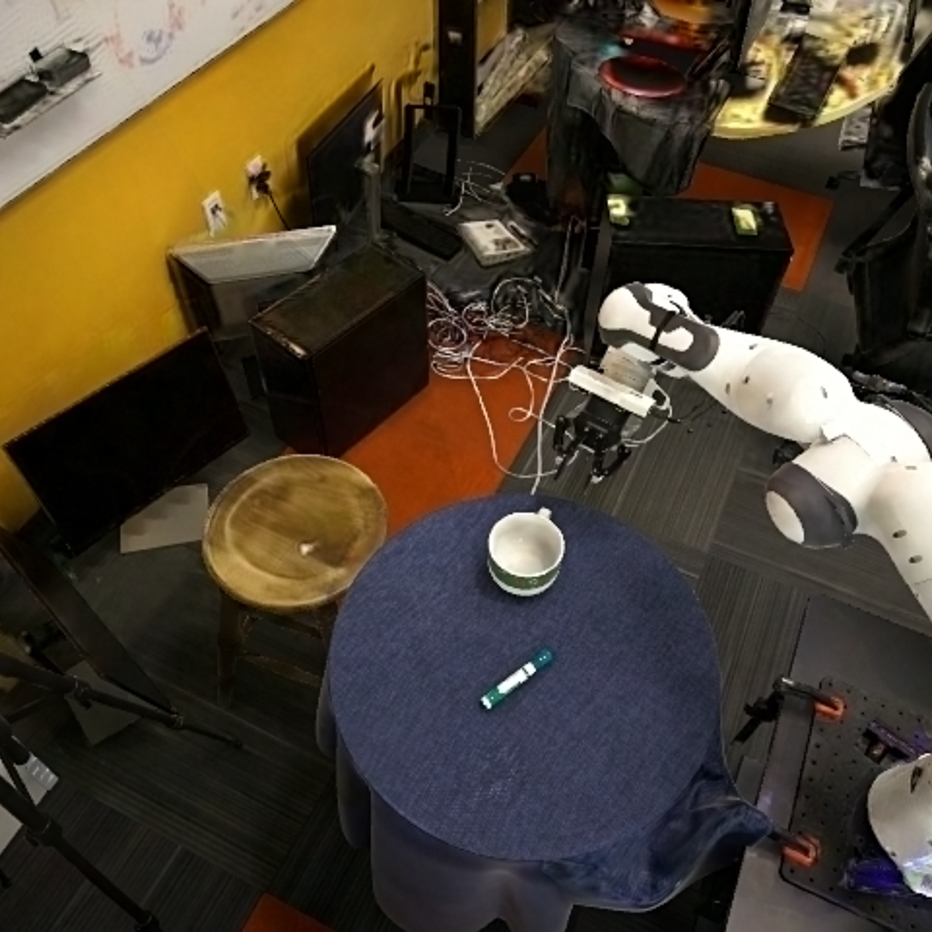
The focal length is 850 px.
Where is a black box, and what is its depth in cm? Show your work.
Position in the image: (360, 362)
Edge pixels: (268, 406), (426, 302)
Span in pixels = √((426 − 268)² + (406 − 302)²) = 189 px
Real span ≈ 52.5 cm
Depth = focal length × real span / span in pixels = 850 × 52.5 / 189 = 236.1 cm
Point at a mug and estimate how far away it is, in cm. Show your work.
Position in the image: (536, 560)
Edge pixels: (519, 512), (532, 593)
Span in pixels = √((532 − 519)² + (593 − 512)²) = 82 px
Real span ≈ 13.3 cm
Depth = focal length × real span / span in pixels = 850 × 13.3 / 82 = 137.9 cm
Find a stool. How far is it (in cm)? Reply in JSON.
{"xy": [278, 562], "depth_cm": 155.6}
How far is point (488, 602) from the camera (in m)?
1.363
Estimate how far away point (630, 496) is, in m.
2.423
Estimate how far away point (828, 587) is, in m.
2.270
